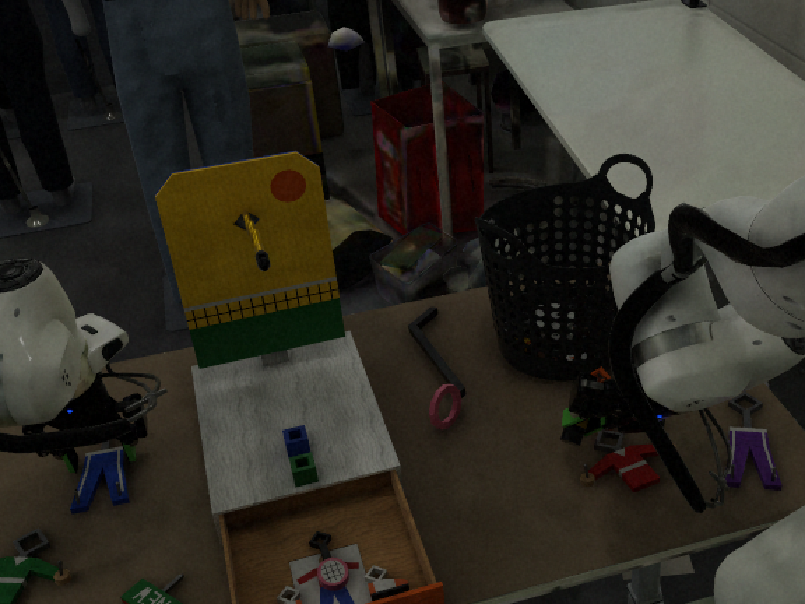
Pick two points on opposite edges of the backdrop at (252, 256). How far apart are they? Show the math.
Physical span ≈ 20.1 cm
Endpoints: (174, 273), (331, 239)
Apparent span = sqrt((331 - 174)^2 + (273 - 239)^2) = 161 px
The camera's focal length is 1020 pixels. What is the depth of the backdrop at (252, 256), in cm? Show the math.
Distance = focal length * physical span / apparent span = 1020 * 20.1 / 161 = 127.3 cm
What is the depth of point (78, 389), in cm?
119.5
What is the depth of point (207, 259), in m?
1.294
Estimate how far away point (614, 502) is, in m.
1.250
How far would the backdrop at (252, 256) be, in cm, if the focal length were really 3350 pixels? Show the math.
Distance = focal length * physical span / apparent span = 3350 * 20.1 / 161 = 418.2 cm
